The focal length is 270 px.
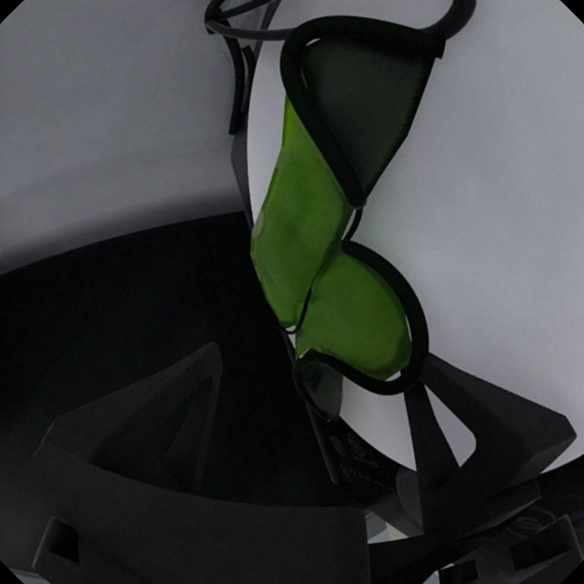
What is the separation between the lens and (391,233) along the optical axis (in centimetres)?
10.4

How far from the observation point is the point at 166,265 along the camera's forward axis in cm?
38.5

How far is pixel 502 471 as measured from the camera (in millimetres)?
39

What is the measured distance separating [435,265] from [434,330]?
0.03m

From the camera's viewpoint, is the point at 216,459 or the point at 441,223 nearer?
the point at 441,223

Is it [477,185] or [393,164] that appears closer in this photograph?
[477,185]

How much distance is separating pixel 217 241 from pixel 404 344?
0.37 m

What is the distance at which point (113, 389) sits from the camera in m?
0.32

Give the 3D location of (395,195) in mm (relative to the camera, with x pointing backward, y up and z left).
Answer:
(-96, 38, -40)

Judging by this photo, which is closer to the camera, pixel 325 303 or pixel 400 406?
pixel 400 406

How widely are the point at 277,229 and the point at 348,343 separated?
7.5 centimetres

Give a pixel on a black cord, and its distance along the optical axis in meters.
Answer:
[250,7], 0.096 meters

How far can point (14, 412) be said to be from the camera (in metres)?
0.25

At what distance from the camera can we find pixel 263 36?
9.3 cm

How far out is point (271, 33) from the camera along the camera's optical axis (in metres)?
0.09

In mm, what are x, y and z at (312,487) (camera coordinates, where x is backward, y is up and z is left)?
(-373, -324, -33)

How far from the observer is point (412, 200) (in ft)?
0.29

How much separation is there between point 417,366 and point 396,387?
0.02 meters
